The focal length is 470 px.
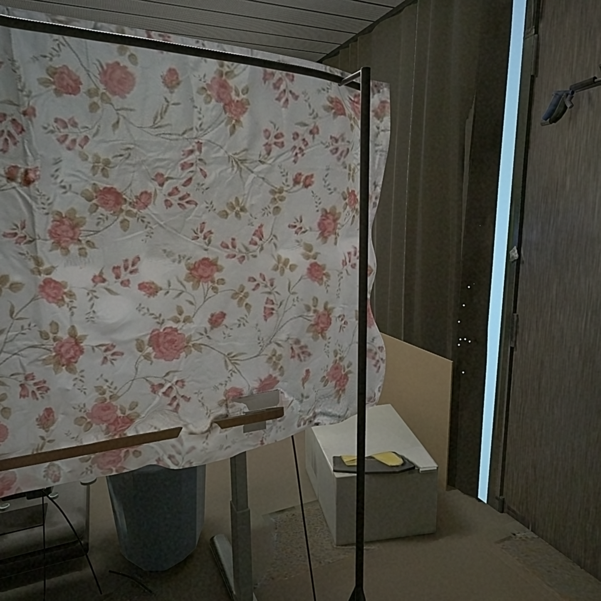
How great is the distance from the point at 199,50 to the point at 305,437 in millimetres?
1977

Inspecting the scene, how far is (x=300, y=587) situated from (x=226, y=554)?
32.5 centimetres

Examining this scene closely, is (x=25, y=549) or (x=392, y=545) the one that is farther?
(x=392, y=545)

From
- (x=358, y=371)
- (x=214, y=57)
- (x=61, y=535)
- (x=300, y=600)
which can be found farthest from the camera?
(x=61, y=535)

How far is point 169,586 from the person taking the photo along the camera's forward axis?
174.8 cm

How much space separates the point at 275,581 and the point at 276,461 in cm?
87.1

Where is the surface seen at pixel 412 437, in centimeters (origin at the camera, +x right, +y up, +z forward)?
(52.9, -64.3, 221.5)

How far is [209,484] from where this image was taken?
2401 mm

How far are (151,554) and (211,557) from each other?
257 mm

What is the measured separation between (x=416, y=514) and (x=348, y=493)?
1.064ft

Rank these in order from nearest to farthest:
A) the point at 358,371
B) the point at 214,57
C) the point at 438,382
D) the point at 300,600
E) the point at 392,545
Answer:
the point at 214,57, the point at 358,371, the point at 300,600, the point at 392,545, the point at 438,382

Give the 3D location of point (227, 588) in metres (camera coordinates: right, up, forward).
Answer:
(-0.271, -1.061, 1.738)

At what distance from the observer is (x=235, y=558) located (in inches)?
63.48

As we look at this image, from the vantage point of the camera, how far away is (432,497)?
198.5cm

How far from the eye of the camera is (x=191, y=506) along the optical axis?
1.820 meters

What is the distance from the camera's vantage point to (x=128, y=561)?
187.5cm

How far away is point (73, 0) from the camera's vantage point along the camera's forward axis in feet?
7.863

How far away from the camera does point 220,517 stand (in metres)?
2.144

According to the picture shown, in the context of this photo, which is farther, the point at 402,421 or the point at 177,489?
the point at 402,421

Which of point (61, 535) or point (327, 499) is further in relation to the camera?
point (327, 499)

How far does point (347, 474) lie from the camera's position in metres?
1.905

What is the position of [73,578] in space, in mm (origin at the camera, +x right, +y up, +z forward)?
(-866, -1057, 1794)

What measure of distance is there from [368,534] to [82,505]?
119.0cm
